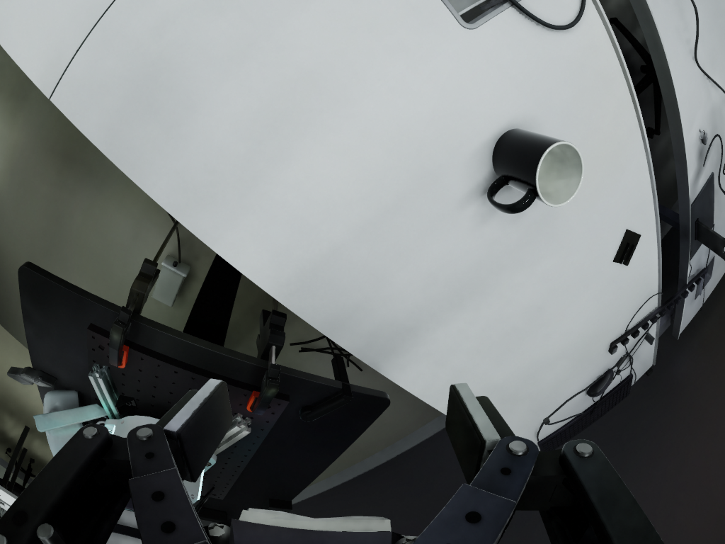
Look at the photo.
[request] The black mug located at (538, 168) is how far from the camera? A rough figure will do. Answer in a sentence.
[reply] In camera coordinates, the black mug located at (538, 168) has a depth of 0.30 metres.
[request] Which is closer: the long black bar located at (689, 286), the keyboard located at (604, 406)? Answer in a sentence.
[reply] Looking at the long black bar located at (689, 286) and the keyboard located at (604, 406), what sits nearer the lens is the long black bar.
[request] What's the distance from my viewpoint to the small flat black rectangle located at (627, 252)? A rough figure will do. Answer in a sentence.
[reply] The camera sees the small flat black rectangle located at (627, 252) at a depth of 0.54 metres.
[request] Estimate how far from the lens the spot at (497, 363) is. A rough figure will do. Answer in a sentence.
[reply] In camera coordinates, the spot at (497, 363) has a depth of 0.62 metres.
